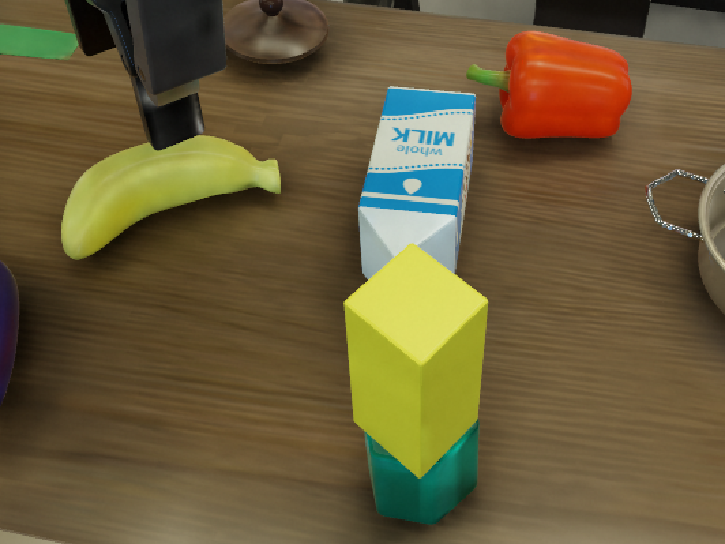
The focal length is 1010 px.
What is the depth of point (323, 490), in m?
0.360
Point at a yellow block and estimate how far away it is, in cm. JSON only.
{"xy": [405, 337], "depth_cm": 27.7}
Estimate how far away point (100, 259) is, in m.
0.429
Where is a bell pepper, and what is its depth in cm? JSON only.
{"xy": [577, 107], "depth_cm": 45.7}
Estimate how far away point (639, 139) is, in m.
0.483
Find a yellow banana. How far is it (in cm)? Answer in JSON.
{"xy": [184, 167], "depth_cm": 43.0}
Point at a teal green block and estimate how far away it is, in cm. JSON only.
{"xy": [461, 464], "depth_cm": 33.7}
